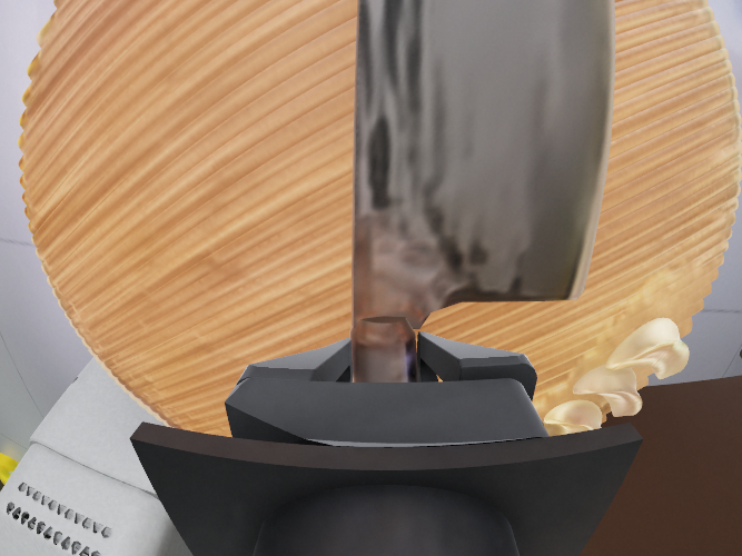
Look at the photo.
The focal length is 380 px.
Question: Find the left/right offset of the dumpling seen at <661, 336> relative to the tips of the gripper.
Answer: Right: 6.3 inches.

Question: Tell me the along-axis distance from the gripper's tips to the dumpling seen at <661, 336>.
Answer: 0.4 inches.

